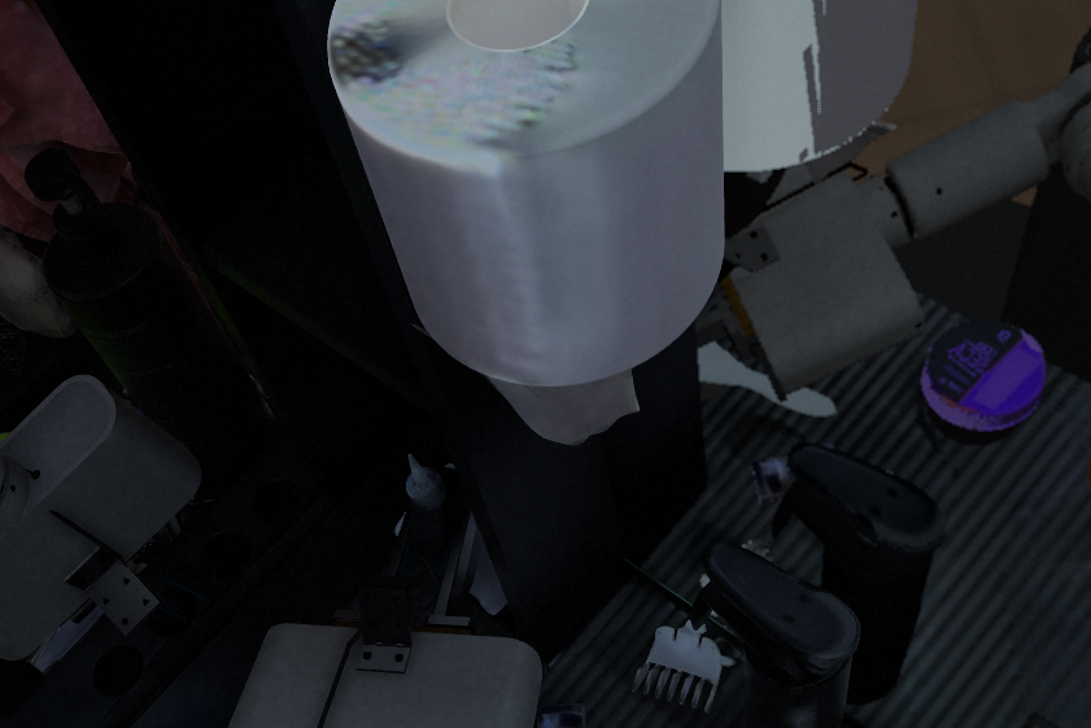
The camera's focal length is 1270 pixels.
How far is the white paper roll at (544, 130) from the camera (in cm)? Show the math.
True size ≈ 10.4 cm
Edges: (351, 133), (722, 128)
Size in pixels = sqrt((722 - 351)^2 + (133 - 128)^2) = 371 px
Distance from the camera = focal length * true size / size in pixels = 1270 * 10.4 / 371 = 35.6 cm
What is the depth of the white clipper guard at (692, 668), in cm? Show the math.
True size ≈ 4.7 cm
Edges: (651, 649), (718, 680)
Size in pixels = sqrt((718 - 651)^2 + (680 - 649)^2) = 74 px
Distance from the camera = focal length * true size / size in pixels = 1270 * 4.7 / 74 = 80.7 cm
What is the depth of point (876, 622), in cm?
62.8
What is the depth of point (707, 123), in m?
0.353
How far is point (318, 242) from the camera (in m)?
0.645
